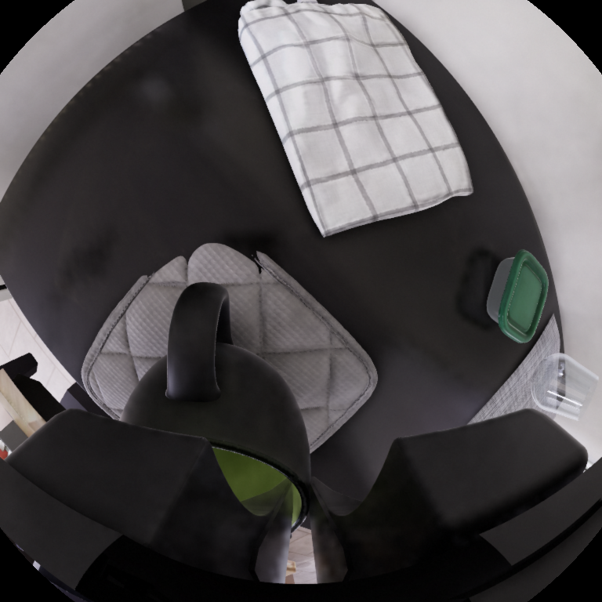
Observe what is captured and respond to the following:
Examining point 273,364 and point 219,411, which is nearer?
point 219,411

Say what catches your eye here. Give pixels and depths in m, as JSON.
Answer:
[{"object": "white checked towel", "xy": [366, 165], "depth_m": 0.171}, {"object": "glass", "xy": [575, 389], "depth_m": 0.189}]

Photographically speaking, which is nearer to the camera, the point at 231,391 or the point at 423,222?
the point at 231,391

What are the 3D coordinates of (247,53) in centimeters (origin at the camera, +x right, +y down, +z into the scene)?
(-4.4, -20.2, 14.0)

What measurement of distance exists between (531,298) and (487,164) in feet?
0.503

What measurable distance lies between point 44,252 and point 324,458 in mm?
331

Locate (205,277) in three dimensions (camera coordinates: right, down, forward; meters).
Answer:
(-0.067, -0.016, 0.175)

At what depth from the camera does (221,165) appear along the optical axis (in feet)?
0.540

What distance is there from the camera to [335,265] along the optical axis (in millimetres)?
193

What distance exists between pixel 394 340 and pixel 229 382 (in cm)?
16.0

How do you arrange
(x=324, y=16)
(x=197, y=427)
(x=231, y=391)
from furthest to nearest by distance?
(x=324, y=16) → (x=231, y=391) → (x=197, y=427)

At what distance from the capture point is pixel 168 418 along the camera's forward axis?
0.249ft

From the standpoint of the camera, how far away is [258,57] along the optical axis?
0.449 ft

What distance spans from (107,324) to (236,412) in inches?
5.85

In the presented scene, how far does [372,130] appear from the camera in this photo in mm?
165

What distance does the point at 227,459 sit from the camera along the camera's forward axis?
161 millimetres

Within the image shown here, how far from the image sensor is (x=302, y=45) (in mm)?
130

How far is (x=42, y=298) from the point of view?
0.151 meters
